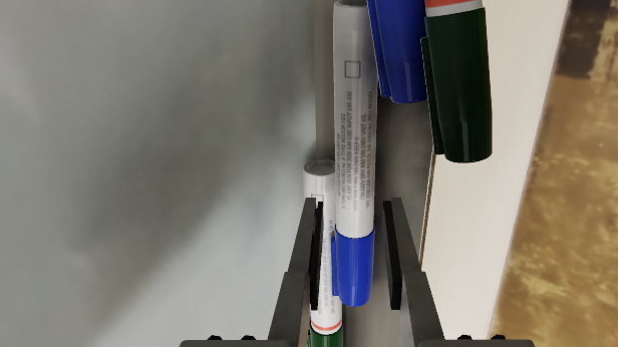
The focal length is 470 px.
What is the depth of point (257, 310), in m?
0.21
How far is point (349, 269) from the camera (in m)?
0.21
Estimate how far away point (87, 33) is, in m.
0.11
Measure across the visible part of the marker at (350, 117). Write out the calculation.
True size ≈ 1.6 cm
Edges: (334, 118), (376, 117)
Apparent size = √((376 - 334)² + (118 - 117)²) = 42 px
